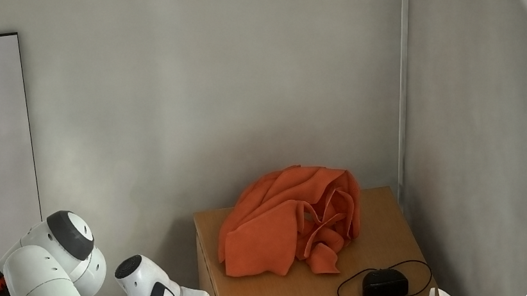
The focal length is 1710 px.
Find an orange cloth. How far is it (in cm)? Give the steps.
Location: (254, 240)
Edge pixels: (223, 222), (359, 218)
Size in the image = √((359 - 223)² + (222 - 218)²) = 136 px
Real size ≈ 30.9 cm
Distance = focal length · real size / size in the image = 1710 · 30.9 / 136 = 388.5 cm
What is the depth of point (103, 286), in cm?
426.4
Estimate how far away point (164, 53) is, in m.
3.914
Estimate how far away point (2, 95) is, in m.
3.892
